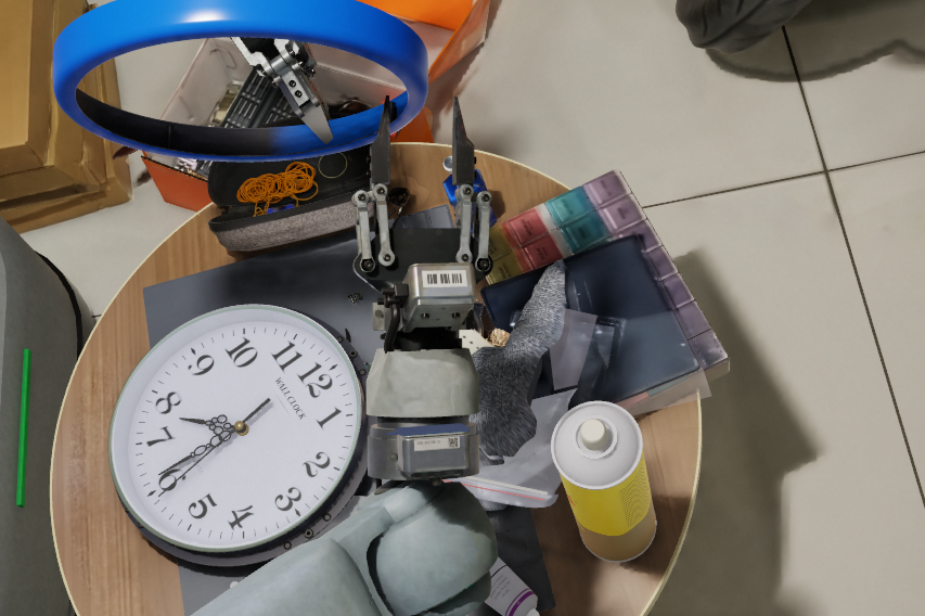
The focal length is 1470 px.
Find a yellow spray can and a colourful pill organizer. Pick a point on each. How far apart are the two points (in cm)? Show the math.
Yellow spray can: at (608, 527), depth ≈ 113.4 cm
Colourful pill organizer: at (538, 227), depth ≈ 134.5 cm
Difference across the image ≈ 23.3 cm
Depth difference = 134.5 − 113.4 = 21.1 cm
Straight-line distance = √(difference across the image² + depth difference²) = √(23.3² + 21.1²) = 31.4 cm
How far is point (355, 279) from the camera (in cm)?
137.5
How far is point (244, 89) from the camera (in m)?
1.738
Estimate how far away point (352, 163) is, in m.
1.433
